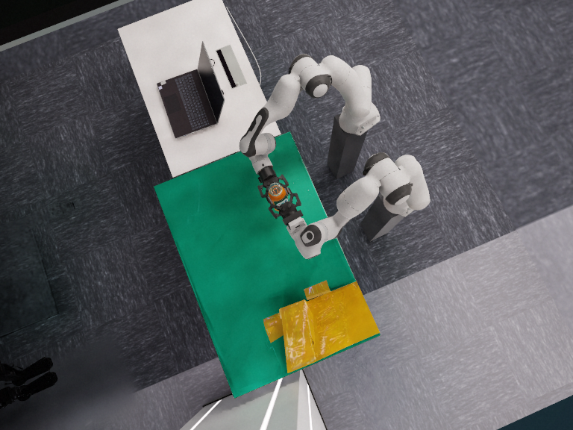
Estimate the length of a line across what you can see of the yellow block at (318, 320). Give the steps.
Actual size ≈ 45.2 cm
Opposite edges: (283, 337), (365, 300)
Size in pixels = sqrt((365 - 283)^2 + (337 - 300)^2) = 90 px
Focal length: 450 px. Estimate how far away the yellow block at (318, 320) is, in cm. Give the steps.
Depth = focal length * actual size / size in pixels = 450 * 45.2 / 90 = 226.0 cm
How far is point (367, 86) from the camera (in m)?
2.088
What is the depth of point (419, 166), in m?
1.768
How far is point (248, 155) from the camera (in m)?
2.071
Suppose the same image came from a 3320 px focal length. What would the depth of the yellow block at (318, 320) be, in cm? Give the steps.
Depth = focal length * actual size / size in pixels = 3320 * 45.2 / 90 = 1667.4 cm
